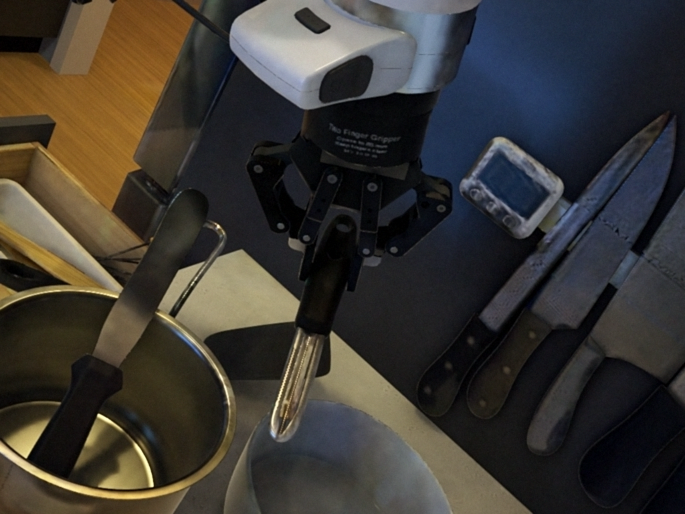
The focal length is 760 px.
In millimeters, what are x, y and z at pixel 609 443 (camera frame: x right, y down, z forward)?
(243, 169, 689)

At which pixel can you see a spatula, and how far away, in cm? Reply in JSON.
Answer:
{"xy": [132, 300], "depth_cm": 53.6}

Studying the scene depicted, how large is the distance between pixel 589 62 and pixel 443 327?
0.940 ft

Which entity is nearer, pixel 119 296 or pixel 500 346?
pixel 119 296

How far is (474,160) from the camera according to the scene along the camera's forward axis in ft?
2.34

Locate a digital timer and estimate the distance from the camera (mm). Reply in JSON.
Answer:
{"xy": [513, 185], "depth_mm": 673}

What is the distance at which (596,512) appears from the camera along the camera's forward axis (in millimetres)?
729

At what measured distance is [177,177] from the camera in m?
0.93

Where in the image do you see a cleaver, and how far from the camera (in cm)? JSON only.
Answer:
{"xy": [621, 330], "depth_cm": 67.0}

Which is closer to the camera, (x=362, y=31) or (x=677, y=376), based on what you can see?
(x=362, y=31)

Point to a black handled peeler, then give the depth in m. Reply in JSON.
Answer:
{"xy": [312, 312], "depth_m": 0.517}

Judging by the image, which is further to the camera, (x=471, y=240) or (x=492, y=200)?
(x=471, y=240)

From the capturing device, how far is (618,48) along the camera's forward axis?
0.63 m

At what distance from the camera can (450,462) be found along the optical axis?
75.6 cm

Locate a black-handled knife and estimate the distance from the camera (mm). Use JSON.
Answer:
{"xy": [627, 456], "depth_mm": 683}

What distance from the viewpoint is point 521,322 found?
0.71m

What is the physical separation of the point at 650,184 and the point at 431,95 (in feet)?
0.97

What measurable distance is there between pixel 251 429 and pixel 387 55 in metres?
0.39

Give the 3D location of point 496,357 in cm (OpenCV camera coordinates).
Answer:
(14.7, 9.6, 72.7)

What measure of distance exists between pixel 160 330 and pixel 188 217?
0.291ft

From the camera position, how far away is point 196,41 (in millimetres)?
872

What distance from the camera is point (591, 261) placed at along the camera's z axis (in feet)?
2.20
